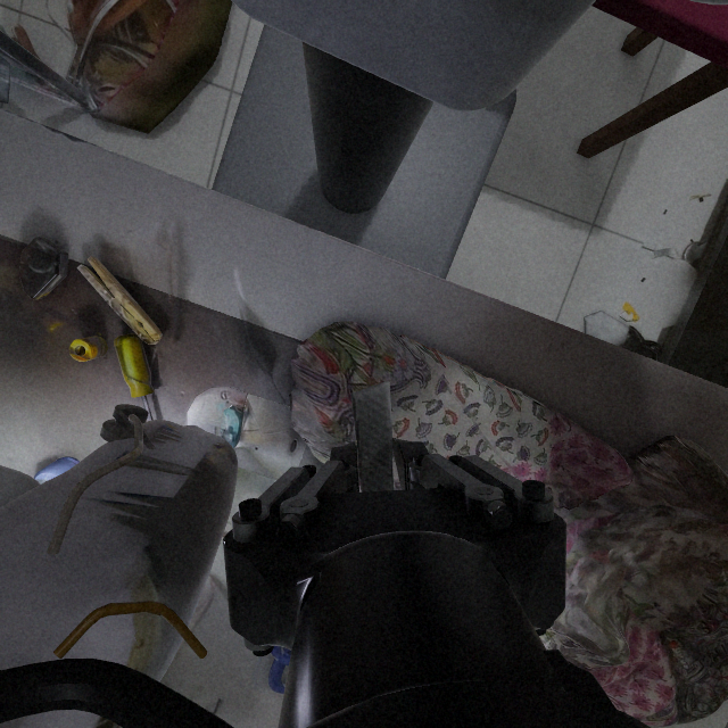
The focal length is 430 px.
[request] Find the real distance, not the image one, between the small yellow cylinder @ (88, 350) and the dark grey angular block @ (48, 271).
[reply] Approx. 64mm
[request] please estimate depth for the small yellow cylinder @ (88, 350)
[reply] Approx. 316mm
[request] If I'm looking through this camera, how far away is the dark grey angular block @ (48, 271)?
[reply] Approx. 313mm
[request] What's the as-the-crow-flies distance from the wooden clothespin @ (123, 309) to the spot at pixel (328, 274)?
[reply] Approx. 156mm
[request] Say which is nearer to the lens: the spot at pixel (419, 569) or the spot at pixel (568, 575).
[reply] The spot at pixel (419, 569)
[request] please estimate depth for the wooden clothespin @ (123, 309)
[reply] Approx. 324mm
[request] How far is the spot at pixel (681, 489) to the spot at pixel (54, 374)?
[reply] Approx. 507mm
